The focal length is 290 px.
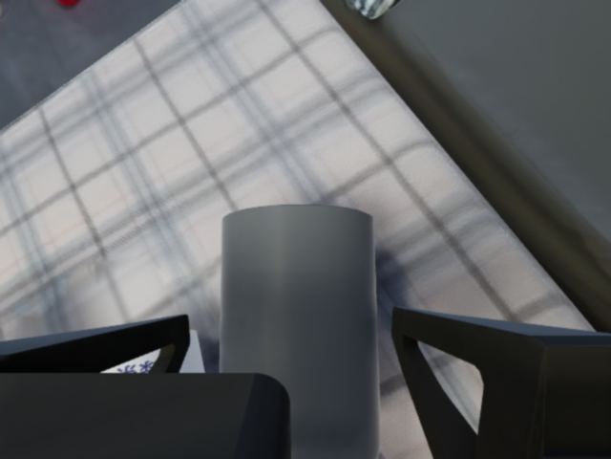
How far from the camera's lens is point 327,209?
10.9 centimetres

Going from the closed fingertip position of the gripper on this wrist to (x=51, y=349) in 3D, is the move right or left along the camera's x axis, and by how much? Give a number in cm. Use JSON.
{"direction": "left", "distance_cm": 4.7}

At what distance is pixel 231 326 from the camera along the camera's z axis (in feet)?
0.364

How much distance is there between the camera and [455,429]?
88 millimetres

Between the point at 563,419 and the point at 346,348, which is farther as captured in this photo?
the point at 346,348

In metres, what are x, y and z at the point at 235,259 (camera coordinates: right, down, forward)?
(-0.027, 0.012, 0.113)

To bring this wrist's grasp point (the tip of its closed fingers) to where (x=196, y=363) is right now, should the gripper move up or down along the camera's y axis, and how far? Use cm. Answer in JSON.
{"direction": "down", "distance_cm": 2.7}

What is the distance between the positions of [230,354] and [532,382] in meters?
0.092

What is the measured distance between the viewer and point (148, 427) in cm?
3.9

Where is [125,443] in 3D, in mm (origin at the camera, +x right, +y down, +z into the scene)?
(-23, 28, 37)

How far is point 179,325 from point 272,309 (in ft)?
0.141

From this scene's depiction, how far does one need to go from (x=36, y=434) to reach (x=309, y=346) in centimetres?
7.2

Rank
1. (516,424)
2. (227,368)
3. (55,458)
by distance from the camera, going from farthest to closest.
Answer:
(227,368) → (516,424) → (55,458)

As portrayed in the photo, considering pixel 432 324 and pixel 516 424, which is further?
pixel 432 324

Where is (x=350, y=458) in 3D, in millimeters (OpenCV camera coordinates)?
(16, 78, 99)

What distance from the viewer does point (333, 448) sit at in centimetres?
9.7

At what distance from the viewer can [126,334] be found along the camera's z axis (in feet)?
0.278

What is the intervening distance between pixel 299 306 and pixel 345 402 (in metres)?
0.037

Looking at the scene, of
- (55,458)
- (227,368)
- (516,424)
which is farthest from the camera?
(227,368)

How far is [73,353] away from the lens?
67 millimetres

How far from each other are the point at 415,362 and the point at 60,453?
0.103 meters

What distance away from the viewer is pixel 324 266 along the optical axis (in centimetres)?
10.5

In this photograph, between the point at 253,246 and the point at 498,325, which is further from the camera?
the point at 253,246

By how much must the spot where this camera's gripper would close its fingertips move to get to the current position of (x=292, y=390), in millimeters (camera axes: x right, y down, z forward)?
(2, 12, -30)

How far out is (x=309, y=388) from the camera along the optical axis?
9.8 centimetres

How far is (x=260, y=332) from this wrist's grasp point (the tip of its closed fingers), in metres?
0.027

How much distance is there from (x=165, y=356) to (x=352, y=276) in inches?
3.09
